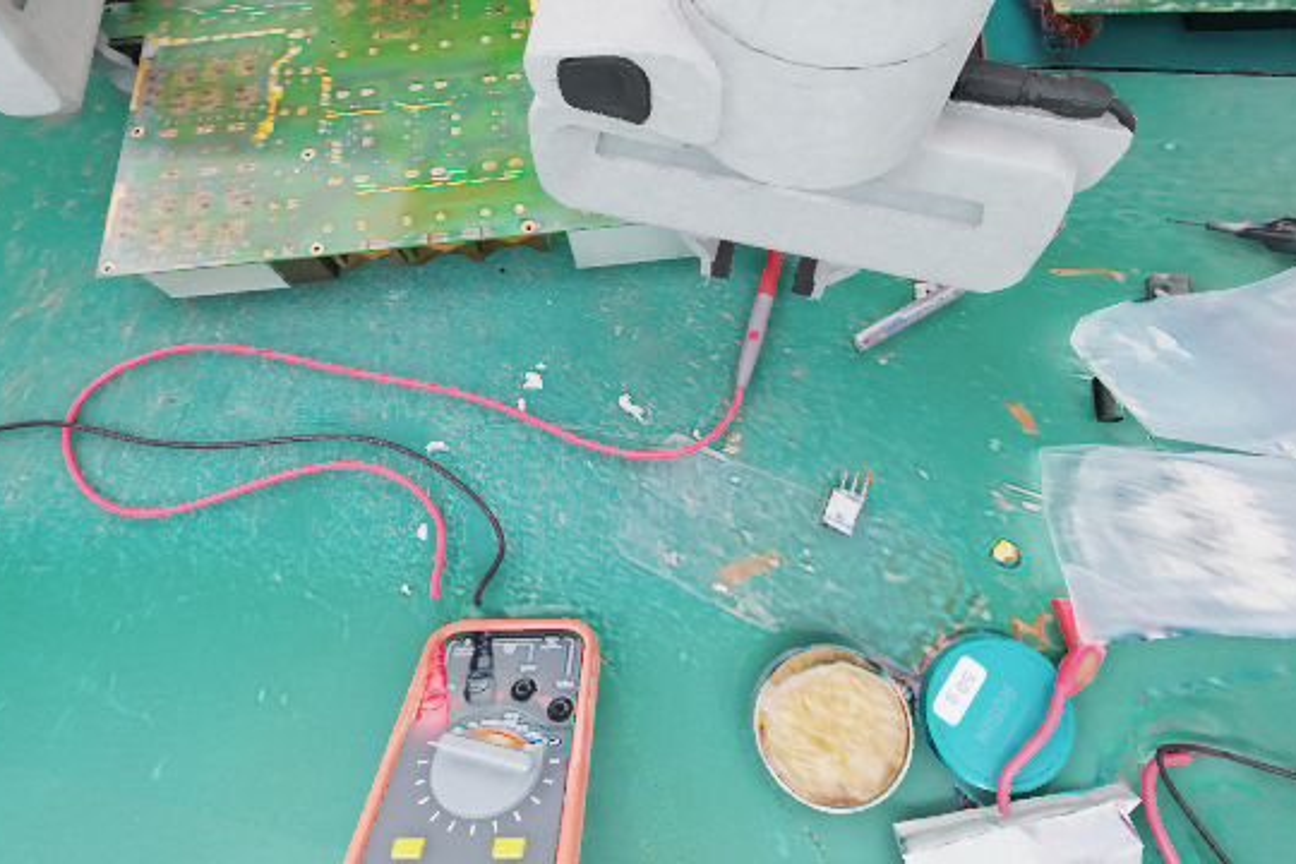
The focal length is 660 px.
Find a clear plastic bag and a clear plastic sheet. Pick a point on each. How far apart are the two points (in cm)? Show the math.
Clear plastic bag: at (1186, 553), depth ≈ 30.6 cm
Clear plastic sheet: at (723, 531), depth ≈ 32.8 cm
Offset in the image plane ≈ 21.1 cm
Depth offset = 32.8 − 30.6 = 2.2 cm
Distance = √(offset in the image plane² + depth offset²) = √(21.1² + 2.2²) = 21.2 cm
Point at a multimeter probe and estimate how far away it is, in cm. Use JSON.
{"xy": [762, 320], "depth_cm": 35.5}
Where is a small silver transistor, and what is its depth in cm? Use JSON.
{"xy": [841, 510], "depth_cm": 32.4}
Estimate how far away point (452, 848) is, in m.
0.224
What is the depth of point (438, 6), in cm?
39.7
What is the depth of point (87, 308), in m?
0.386
